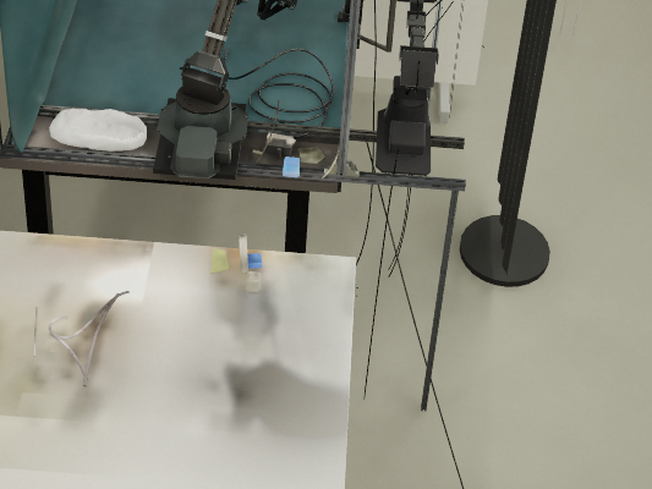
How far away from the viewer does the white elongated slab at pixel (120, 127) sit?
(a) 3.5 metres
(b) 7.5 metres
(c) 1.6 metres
a
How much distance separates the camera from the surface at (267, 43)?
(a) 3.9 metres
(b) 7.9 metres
a
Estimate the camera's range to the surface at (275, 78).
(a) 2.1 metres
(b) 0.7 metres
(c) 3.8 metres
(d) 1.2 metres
c
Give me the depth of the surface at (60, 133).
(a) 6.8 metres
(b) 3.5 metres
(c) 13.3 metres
b
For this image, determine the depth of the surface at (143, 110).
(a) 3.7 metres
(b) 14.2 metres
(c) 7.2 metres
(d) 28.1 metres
a
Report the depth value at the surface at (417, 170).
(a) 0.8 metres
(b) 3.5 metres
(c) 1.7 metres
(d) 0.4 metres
b
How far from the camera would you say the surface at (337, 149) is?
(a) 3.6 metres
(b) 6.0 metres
a
